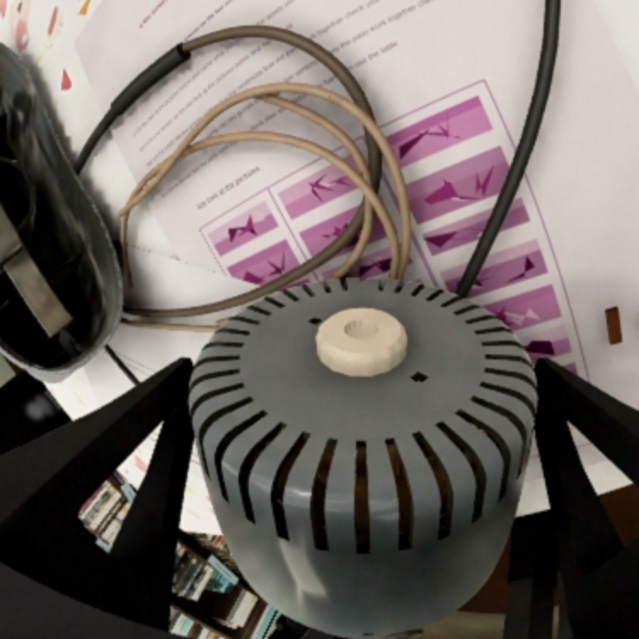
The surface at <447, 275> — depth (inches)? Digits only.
5.1
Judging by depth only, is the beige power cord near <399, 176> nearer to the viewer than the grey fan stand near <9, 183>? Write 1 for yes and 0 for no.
1
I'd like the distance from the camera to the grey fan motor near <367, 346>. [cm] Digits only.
8.6
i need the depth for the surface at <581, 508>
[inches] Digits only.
3.1
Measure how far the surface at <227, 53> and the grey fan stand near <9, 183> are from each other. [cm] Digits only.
17.3
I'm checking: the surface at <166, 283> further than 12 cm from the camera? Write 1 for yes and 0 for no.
1
